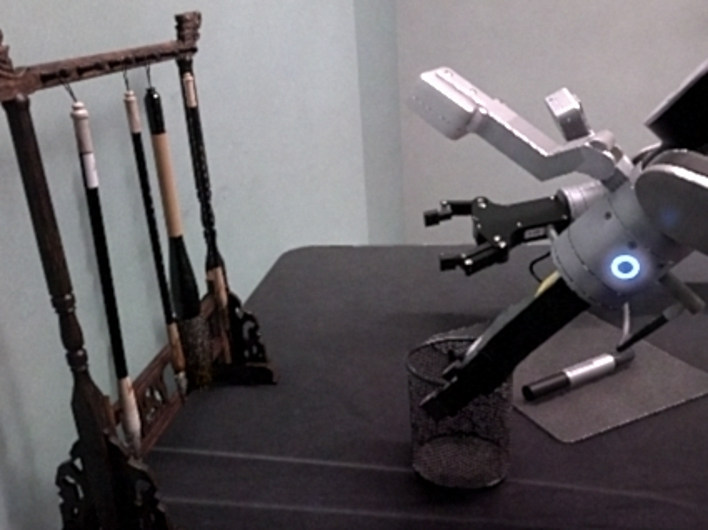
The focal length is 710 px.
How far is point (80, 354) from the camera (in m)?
0.454
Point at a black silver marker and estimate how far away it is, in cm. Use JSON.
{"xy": [588, 367], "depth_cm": 68.6}
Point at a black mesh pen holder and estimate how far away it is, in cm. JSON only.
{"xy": [453, 477], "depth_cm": 56.6}
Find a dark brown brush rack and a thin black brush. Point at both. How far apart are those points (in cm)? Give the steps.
Dark brown brush rack: pixel (125, 509), depth ≈ 49.6 cm
Thin black brush: pixel (154, 237), depth ≈ 53.8 cm
Difference across the image ≈ 19.3 cm
Depth difference = 53.8 - 49.6 = 4.2 cm
Straight-line distance = sqrt(difference across the image^2 + depth difference^2) = sqrt(19.3^2 + 4.2^2) = 19.8 cm
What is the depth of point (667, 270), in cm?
40.7
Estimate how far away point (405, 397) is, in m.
0.695
